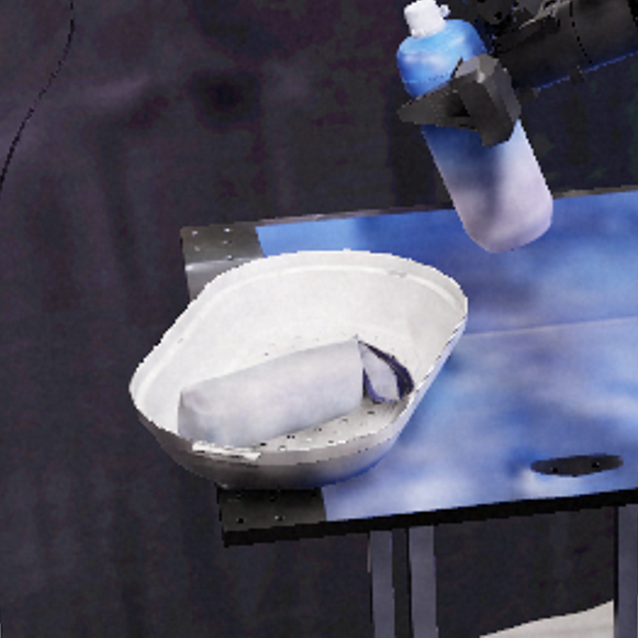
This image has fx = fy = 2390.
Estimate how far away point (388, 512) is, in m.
1.729
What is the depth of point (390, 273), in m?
1.974
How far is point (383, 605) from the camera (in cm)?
220.5
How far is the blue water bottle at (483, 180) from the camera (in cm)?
190.2
